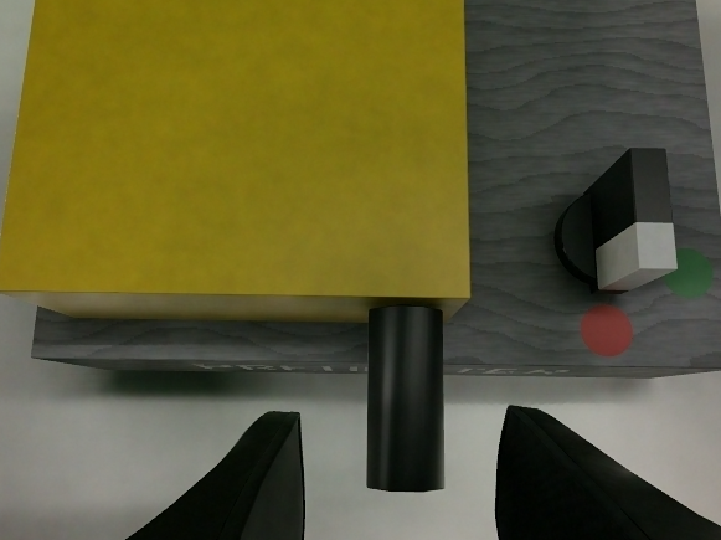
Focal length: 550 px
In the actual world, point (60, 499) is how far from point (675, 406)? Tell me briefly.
Just about 194 mm.
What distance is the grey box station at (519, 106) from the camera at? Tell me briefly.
I'd say 152 mm.
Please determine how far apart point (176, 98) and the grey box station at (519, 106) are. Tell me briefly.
Somewhere around 89 mm.
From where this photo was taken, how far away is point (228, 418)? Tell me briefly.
172 mm.
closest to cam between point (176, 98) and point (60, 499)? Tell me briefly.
Should be point (176, 98).
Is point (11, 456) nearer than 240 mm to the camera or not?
yes
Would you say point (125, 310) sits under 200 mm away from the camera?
yes
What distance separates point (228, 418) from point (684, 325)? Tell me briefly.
Around 131 mm, point to point.
